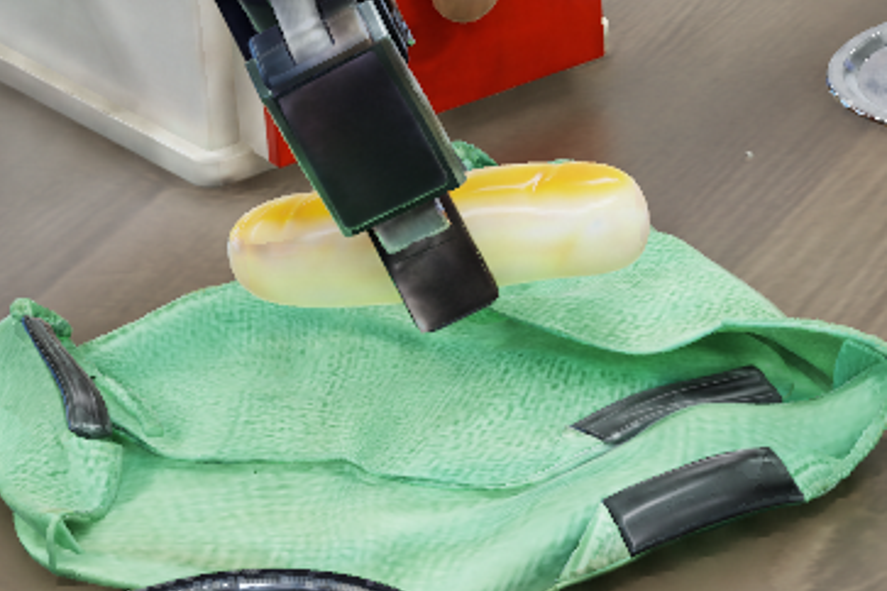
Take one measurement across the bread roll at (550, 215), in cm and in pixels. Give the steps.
True size ≈ 2.9 cm
Edges: (544, 164), (558, 278)
Size in the image = √((558 − 544)² + (278 − 164)²) = 115 px
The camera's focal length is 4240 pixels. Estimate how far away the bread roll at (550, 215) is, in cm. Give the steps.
Depth = focal length × true size ÷ size in the image = 4240 × 2.9 ÷ 115 = 106.9 cm
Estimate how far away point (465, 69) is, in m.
1.22
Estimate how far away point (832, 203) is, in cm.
116.0
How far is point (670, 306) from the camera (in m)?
1.06
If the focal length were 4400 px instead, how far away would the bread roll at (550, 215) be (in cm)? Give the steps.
Depth = focal length × true size ÷ size in the image = 4400 × 2.9 ÷ 115 = 111.0 cm
